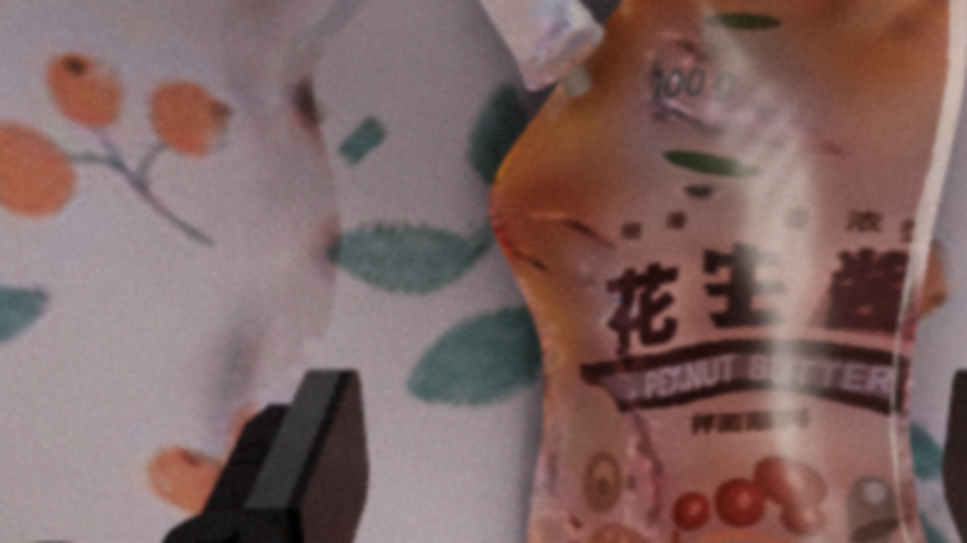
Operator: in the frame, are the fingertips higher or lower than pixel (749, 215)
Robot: Lower.
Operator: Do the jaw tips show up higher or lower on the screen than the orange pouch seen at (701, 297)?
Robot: Lower.
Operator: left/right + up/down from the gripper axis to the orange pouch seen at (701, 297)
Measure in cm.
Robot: Right 1.2 cm / down 1.9 cm.
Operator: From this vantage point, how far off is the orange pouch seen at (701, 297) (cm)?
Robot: 27.3 cm.
